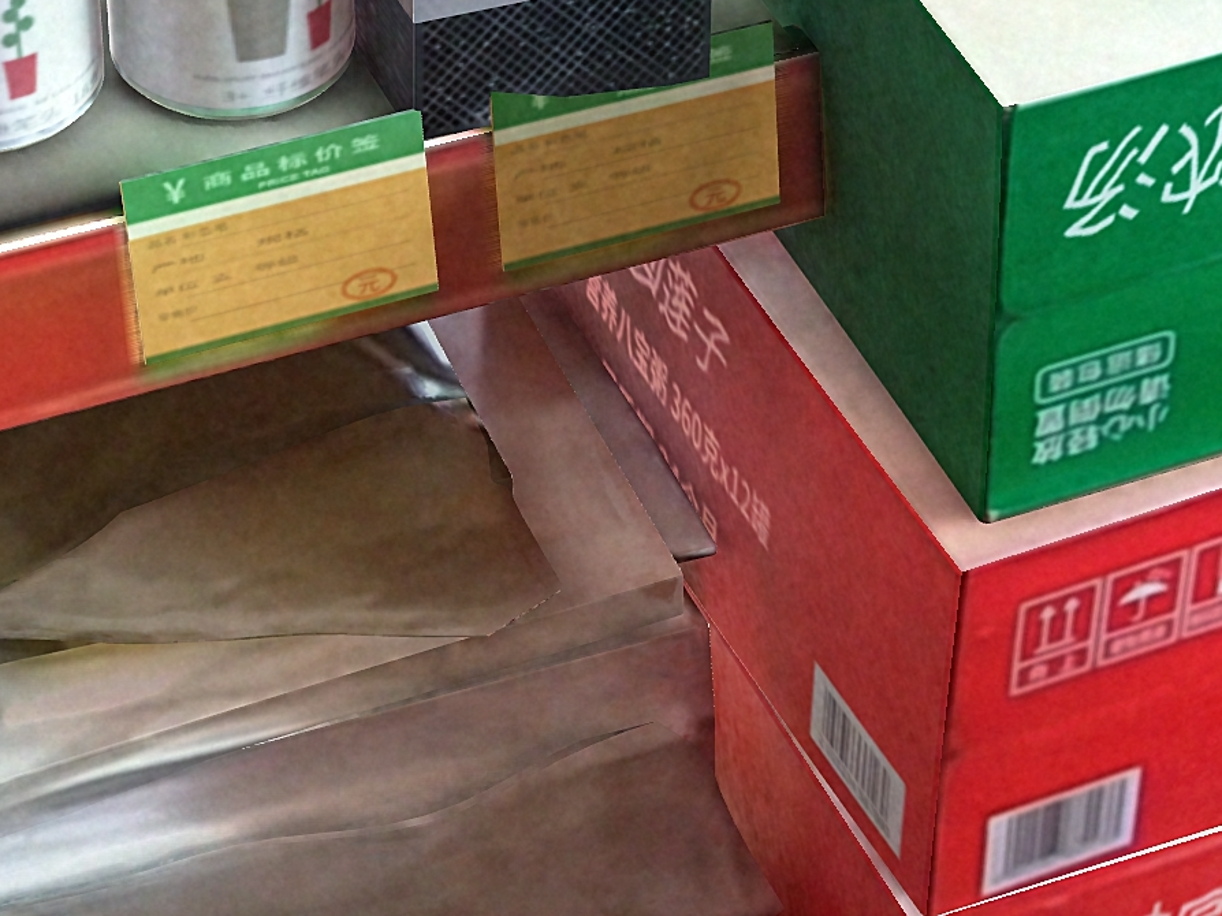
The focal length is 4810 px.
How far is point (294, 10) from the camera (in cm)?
107.2
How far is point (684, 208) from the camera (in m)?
1.11
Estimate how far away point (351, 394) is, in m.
1.20
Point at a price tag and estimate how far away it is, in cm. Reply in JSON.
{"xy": [656, 152], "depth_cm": 110.5}
